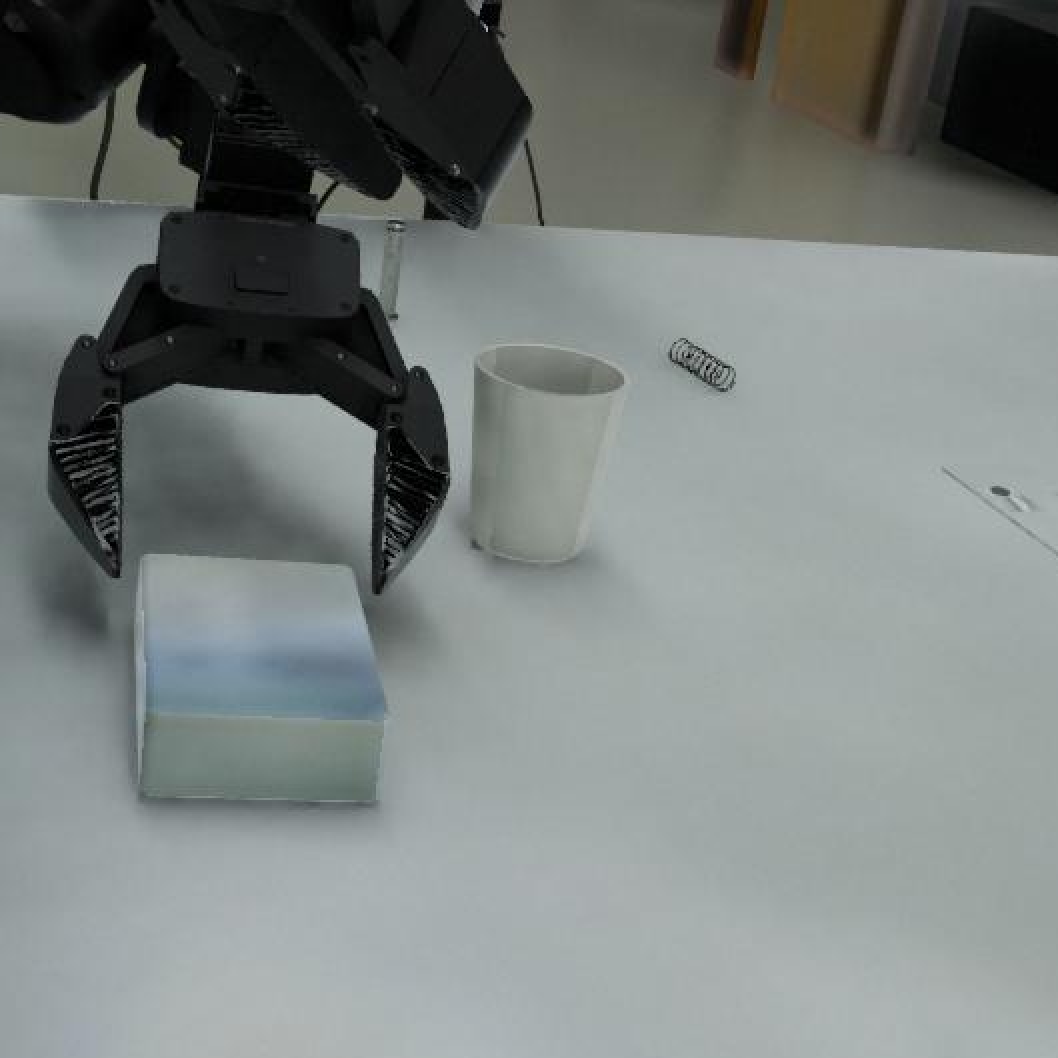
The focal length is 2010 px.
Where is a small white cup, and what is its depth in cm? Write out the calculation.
Pixel: (537, 403)
Edges: (545, 563), (552, 346)
Size in pixels = sqrt((552 - 545)^2 + (563 - 346)^2) = 217 px
True size ≈ 10.0 cm
Distance from the camera = focal length * true size / size in pixels = 2010 * 10.0 / 217 = 92.6 cm
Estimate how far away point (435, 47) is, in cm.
46.1
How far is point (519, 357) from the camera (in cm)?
90.4
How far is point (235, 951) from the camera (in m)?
0.592
